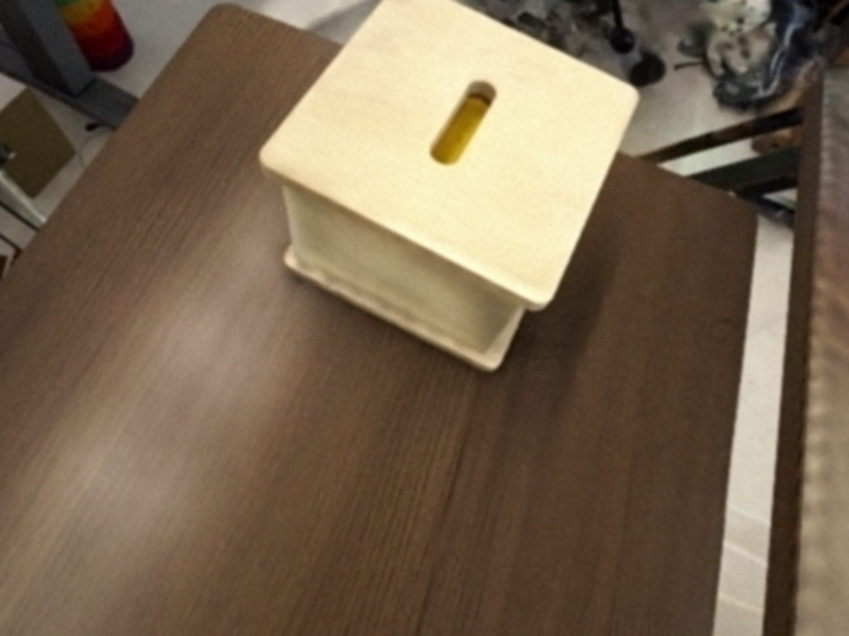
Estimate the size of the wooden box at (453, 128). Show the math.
Actual size ≈ 18.2 cm
Edge pixels: (364, 308), (505, 25)
Size in the image = √((505 − 364)² + (308 − 25)²) = 316 px
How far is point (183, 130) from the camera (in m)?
0.388
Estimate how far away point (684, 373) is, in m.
0.376
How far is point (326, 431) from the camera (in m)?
0.325
